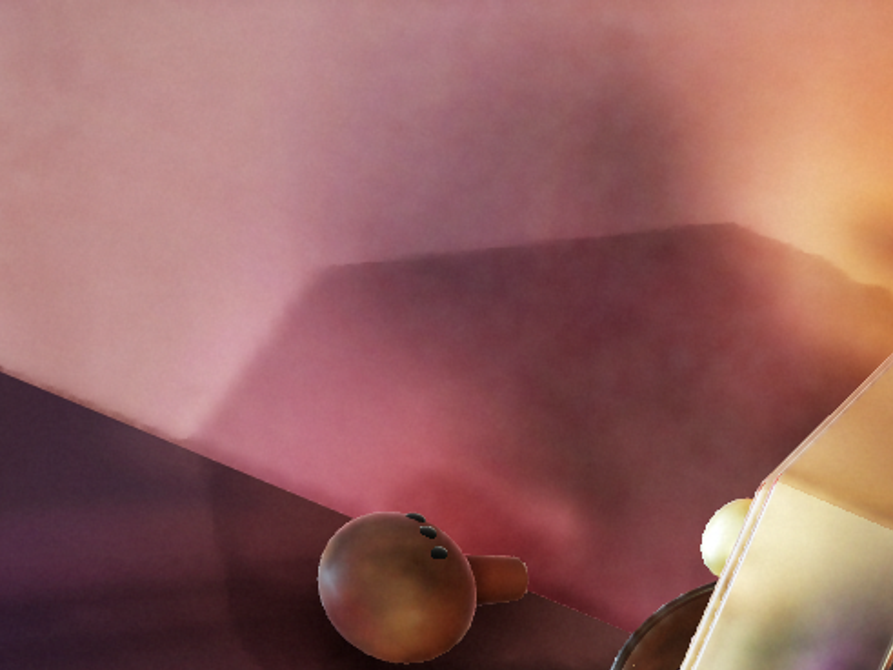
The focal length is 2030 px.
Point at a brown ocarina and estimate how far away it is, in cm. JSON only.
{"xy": [393, 614], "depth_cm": 52.7}
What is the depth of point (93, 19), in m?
0.58
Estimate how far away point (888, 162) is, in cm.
47.9
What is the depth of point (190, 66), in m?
0.57
